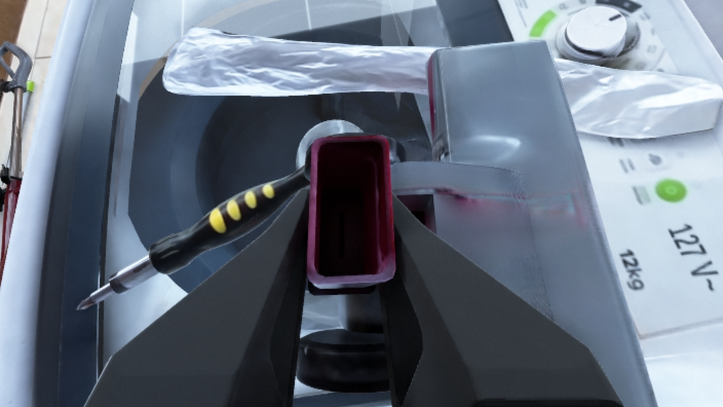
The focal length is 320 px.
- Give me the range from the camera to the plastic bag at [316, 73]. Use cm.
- Maybe 29.7 cm.
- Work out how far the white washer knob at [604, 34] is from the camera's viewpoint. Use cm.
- About 28.2 cm from the camera.
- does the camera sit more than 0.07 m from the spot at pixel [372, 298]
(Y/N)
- Y
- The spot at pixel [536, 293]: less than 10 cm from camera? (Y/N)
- N
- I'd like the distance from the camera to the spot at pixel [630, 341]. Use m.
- Approximately 0.143 m.
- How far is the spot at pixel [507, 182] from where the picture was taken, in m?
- Estimated at 0.153 m.
